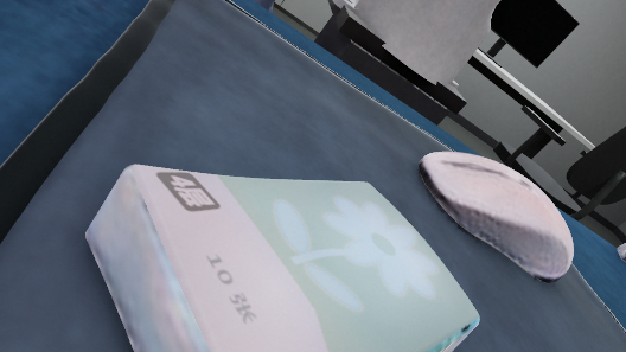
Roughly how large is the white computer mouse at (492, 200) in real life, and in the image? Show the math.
Real span ≈ 9.0 cm
Opposite edges: (426, 155), (572, 256)
Span in pixels = sqrt((572 - 426)^2 + (256 - 155)^2) = 178 px
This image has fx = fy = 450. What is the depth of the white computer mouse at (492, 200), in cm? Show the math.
Depth = focal length * real span / span in pixels = 450 * 9.0 / 178 = 22.8 cm
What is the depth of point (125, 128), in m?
0.12
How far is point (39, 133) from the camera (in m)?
0.10
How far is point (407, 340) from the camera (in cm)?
9.2
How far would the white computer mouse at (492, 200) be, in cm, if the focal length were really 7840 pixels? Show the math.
Depth = focal length * real span / span in pixels = 7840 * 9.0 / 178 = 396.4 cm
